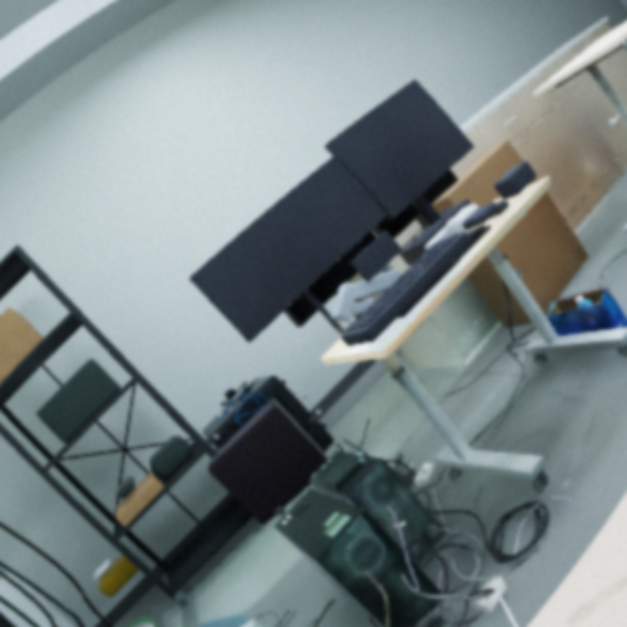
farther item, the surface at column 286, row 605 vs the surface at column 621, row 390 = the surface at column 286, row 605
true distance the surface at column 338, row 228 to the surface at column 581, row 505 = 3 feet
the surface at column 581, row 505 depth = 4 feet
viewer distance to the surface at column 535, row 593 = 4 feet
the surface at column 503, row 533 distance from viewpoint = 4 feet
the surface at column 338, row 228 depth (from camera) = 5 feet
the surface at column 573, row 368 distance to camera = 6 feet
